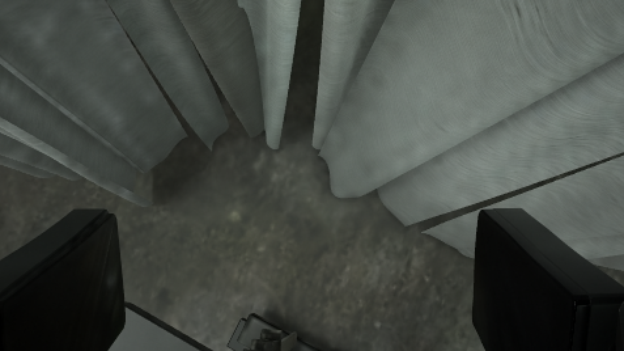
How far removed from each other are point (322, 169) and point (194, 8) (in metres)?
0.804

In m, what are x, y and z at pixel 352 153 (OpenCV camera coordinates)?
(0.074, -0.039, 1.040)

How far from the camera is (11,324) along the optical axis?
0.063m

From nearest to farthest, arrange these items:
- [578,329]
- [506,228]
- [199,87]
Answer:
[578,329]
[506,228]
[199,87]

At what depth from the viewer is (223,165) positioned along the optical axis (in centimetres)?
141.3

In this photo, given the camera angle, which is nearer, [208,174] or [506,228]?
[506,228]

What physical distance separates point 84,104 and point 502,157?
61.2 cm

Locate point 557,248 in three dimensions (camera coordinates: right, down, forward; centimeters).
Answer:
(3.3, 1.0, 7.7)

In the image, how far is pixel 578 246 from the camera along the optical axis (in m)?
0.815

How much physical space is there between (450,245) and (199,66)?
0.736m

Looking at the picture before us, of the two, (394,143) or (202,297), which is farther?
(202,297)

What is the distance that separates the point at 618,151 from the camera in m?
0.524

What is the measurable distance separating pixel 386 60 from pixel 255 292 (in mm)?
818

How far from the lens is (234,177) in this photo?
55.30 inches

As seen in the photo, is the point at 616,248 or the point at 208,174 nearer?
the point at 616,248

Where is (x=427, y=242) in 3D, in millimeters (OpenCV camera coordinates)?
(266, 156, 1319)

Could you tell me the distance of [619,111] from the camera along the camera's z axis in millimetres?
425

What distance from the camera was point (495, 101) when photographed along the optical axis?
1.531 feet

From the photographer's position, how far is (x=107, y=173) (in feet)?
3.811

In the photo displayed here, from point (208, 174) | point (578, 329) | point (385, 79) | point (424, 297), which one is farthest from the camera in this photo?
point (208, 174)

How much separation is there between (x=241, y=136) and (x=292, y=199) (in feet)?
0.669

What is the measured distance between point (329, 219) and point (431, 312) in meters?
0.315

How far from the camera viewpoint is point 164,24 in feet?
2.237
